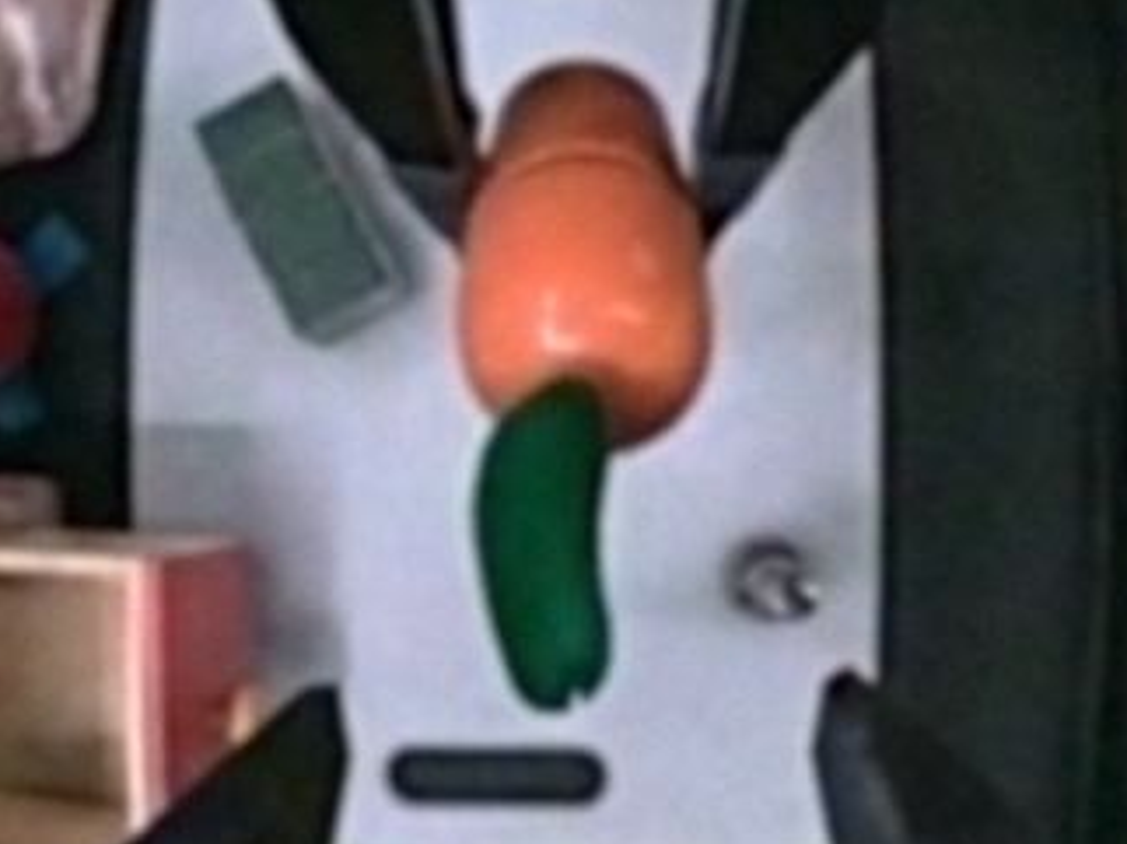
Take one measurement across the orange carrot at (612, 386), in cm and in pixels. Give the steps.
Actual size: about 3.4 cm
Endpoints: (469, 386), (702, 386)
Size in the image = 702 - 469 = 233 px
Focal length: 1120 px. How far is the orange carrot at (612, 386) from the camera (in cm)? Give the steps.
Distance from the camera = focal length * actual size / size in the image = 1120 * 3.4 / 233 = 16.3 cm
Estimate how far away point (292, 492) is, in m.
0.393
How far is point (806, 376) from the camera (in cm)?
38.9
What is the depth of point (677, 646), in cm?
39.6
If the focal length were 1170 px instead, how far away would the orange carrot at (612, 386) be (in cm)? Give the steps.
Distance from the camera = focal length * actual size / size in the image = 1170 * 3.4 / 233 = 17.1 cm
